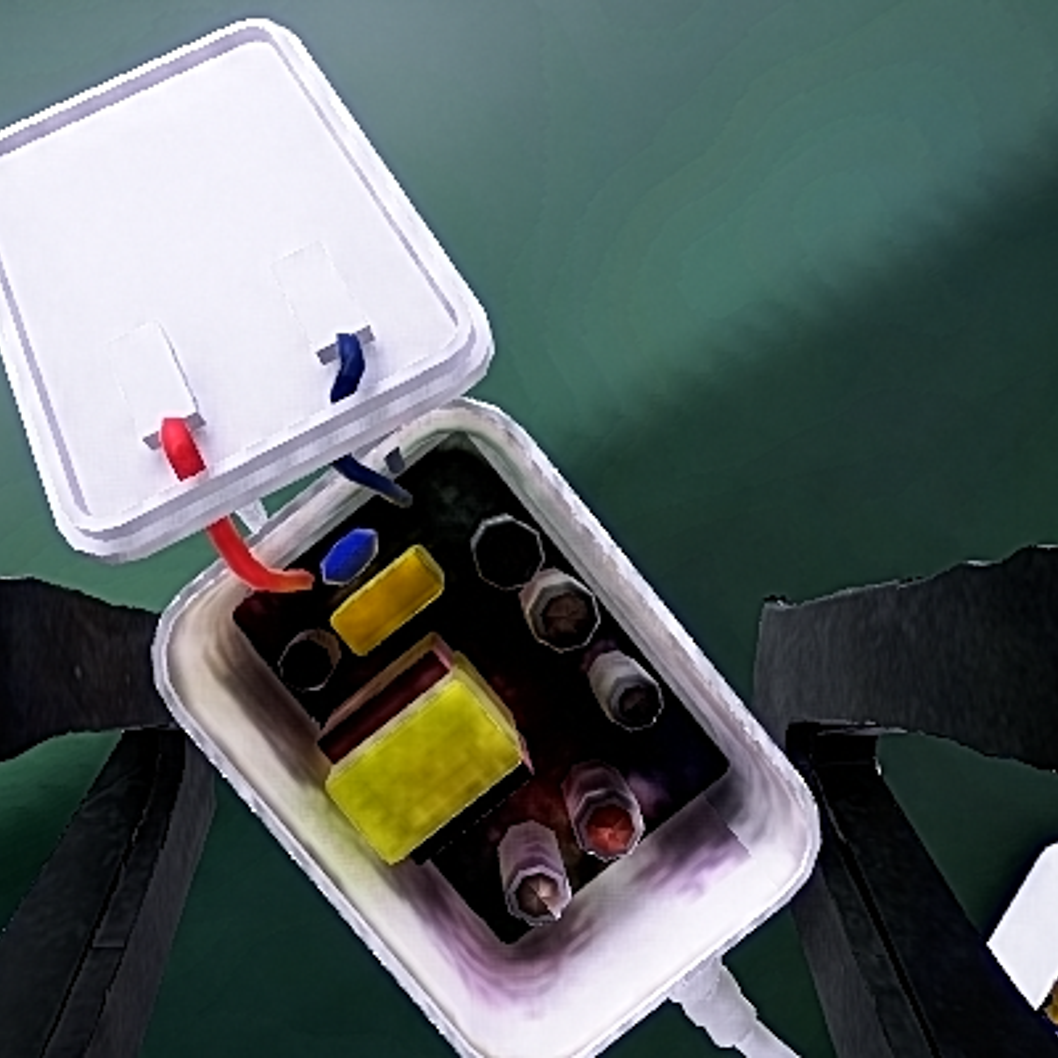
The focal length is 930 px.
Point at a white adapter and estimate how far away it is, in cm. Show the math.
Location: (461, 686)
Endpoints: (53, 108), (661, 1002)
Size in the image = √((661 - 53)² + (1002 - 108)²) = 1081 px
Real size ≈ 8.9 cm
Depth = focal length × real size / size in the image = 930 × 8.9 / 1081 = 7.7 cm
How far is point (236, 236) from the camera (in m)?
0.070
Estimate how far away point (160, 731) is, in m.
0.080
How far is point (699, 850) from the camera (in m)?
0.086
